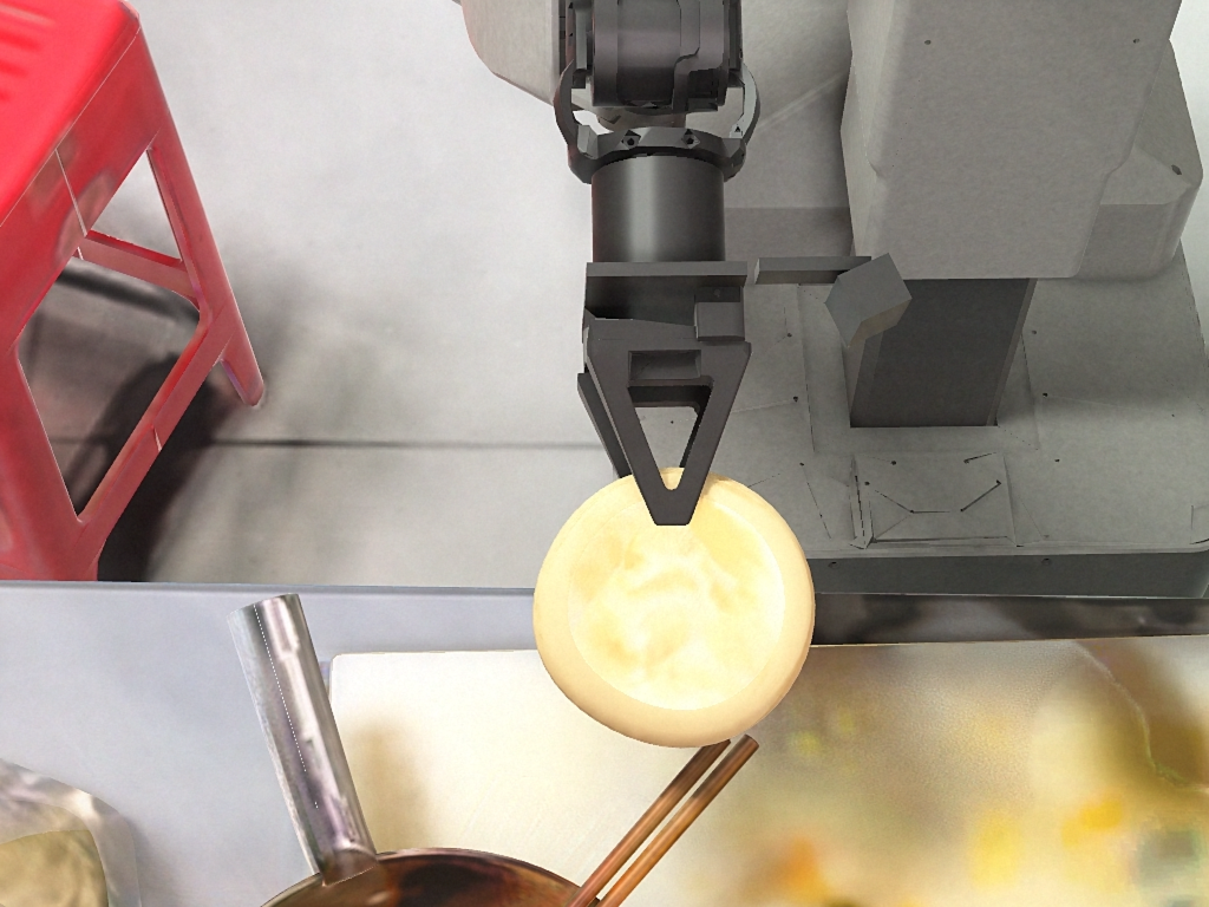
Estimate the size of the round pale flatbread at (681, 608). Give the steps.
Physical span ≈ 11.4 cm
Opposite edges: (552, 544), (801, 669)
Span in pixels = √((801 - 552)² + (669 - 544)²) = 279 px
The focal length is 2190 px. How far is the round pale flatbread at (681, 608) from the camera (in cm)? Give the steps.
Distance from the camera = focal length · physical span / span in pixels = 2190 · 11.4 / 279 = 89.5 cm
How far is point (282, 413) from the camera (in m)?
2.091
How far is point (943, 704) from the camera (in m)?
1.052
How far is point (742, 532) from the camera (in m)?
0.900
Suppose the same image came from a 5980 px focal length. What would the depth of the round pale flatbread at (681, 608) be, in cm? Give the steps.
Distance from the camera = focal length · physical span / span in pixels = 5980 · 11.4 / 279 = 244.3 cm
